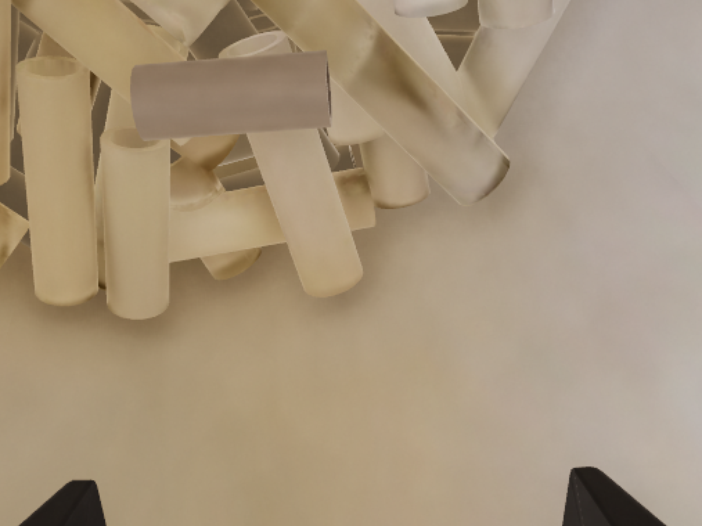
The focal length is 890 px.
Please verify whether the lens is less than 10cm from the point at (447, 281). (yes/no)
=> no
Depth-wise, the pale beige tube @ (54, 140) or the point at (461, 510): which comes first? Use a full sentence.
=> Of the pale beige tube @ (54, 140) and the point at (461, 510), the camera is closer to the point at (461, 510).
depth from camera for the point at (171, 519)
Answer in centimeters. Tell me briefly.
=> The depth of the point at (171, 519) is 20.0cm.
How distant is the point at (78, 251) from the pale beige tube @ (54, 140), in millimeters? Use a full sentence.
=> distance from the pale beige tube @ (54, 140) to the point at (78, 251) is roughly 32mm
